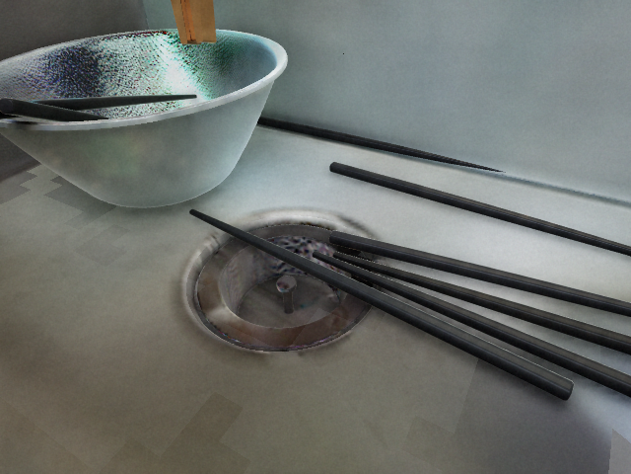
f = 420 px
What is the depth value of the black chopstick at (403, 150)?
(A) 28.8 inches
(B) 13.8 inches
(C) 6.6 inches
(D) 3.1 inches
-> B
camera distance: point (465, 137) less than point (47, 465)?
(A) No
(B) Yes
-> A
How far is point (47, 465) away from the black chopstick at (403, 150)?
(A) 11.9 inches
(B) 6.9 inches
-> A
What distance is point (596, 161) from the camera at?
(A) 19.5 inches
(B) 11.3 inches
-> B
Is it point (185, 169) or point (456, 138) that's closer to the camera?
(A) point (456, 138)
(B) point (185, 169)
-> B
